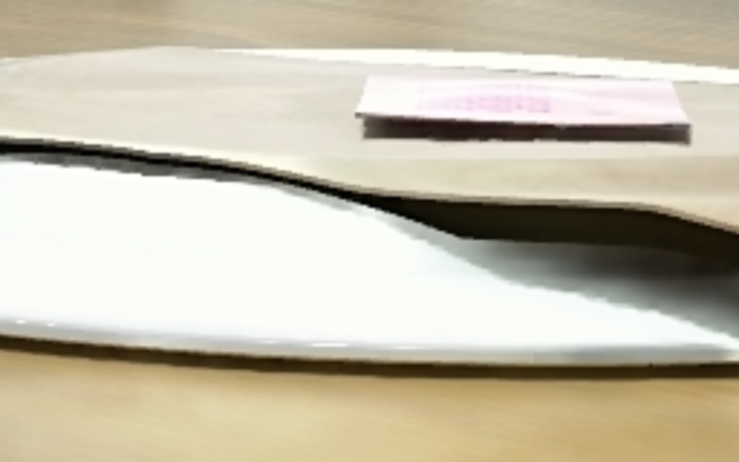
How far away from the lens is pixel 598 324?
1.336 feet

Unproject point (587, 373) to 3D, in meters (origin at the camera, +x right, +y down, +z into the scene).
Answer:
(0.020, 0.013, 0.402)

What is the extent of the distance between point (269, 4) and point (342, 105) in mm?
282

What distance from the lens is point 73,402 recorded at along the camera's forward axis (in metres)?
0.381

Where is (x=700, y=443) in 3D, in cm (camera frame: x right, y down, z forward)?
(2.9, 1.8, 37.0)

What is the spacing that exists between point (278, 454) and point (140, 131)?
0.306 feet

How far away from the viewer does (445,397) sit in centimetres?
38.9

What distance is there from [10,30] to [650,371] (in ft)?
1.031

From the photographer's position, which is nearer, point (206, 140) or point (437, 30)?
point (206, 140)

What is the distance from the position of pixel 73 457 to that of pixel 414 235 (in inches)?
2.82

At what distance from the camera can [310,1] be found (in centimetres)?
76.9

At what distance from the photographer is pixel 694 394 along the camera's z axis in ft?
1.290

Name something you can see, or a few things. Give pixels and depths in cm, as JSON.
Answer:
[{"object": "pink packet", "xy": [596, 93], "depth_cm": 48.0}]

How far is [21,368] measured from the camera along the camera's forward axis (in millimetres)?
398

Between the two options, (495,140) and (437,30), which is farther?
(437,30)

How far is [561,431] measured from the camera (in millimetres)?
374

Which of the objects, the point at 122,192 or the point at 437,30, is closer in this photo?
the point at 122,192

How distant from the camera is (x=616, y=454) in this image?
0.364m
